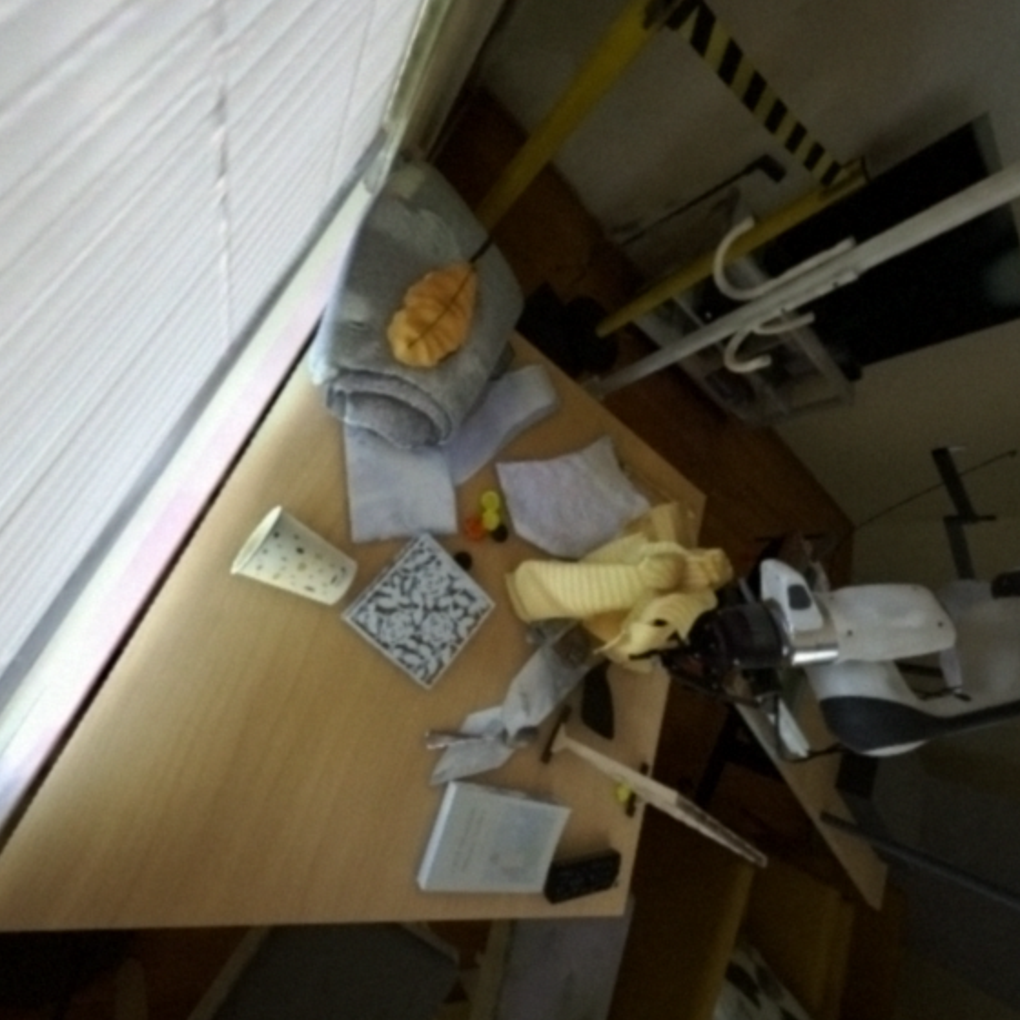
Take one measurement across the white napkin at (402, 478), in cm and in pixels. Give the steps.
Physical size ≈ 15.4 cm
Endpoints: (347, 483), (451, 475)
Apparent size = √((451 − 347)² + (483 − 475)²) = 104 px
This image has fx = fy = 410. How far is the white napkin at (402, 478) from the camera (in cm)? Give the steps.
Distance = focal length × physical size / apparent size = 410 × 15.4 / 104 = 60.7 cm
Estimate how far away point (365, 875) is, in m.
0.530
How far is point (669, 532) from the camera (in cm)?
63.0
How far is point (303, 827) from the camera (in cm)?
49.6
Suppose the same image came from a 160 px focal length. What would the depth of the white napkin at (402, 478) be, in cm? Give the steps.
Distance = focal length × physical size / apparent size = 160 × 15.4 / 104 = 23.7 cm
